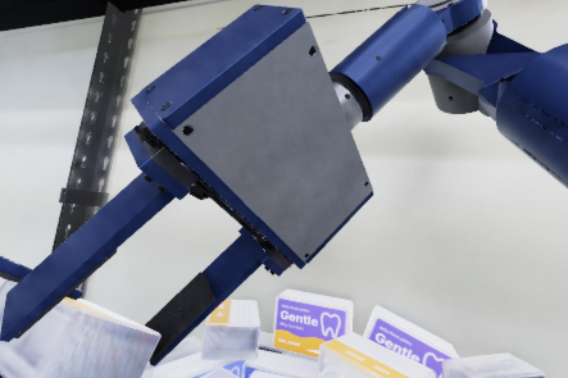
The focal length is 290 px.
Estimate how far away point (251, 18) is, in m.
0.145
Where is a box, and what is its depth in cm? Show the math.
Pixel: (225, 341)
Endpoints: (204, 329), (260, 329)
Span in the image = 260 - 204 = 56 px
Physical span ~ 5.7 cm
Distance from the camera = focal length * physical span / span in the image = 290 * 5.7 / 56 = 29.5 cm
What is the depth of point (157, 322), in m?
0.190
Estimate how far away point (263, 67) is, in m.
0.127
